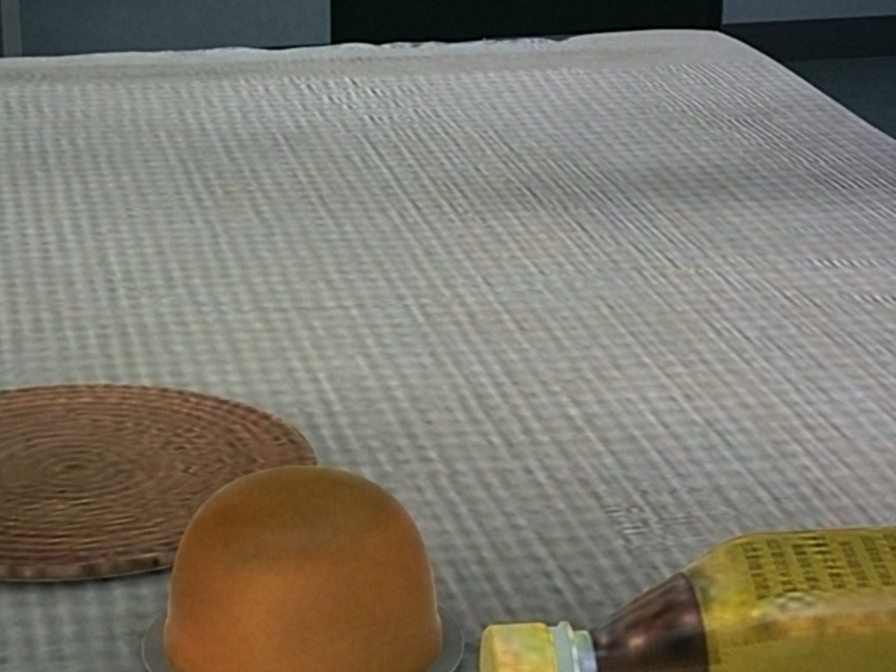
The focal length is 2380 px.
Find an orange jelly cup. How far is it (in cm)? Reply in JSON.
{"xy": [315, 634], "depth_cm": 63.7}
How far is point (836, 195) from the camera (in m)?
1.108
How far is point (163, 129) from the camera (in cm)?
122.1
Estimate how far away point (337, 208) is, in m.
1.089
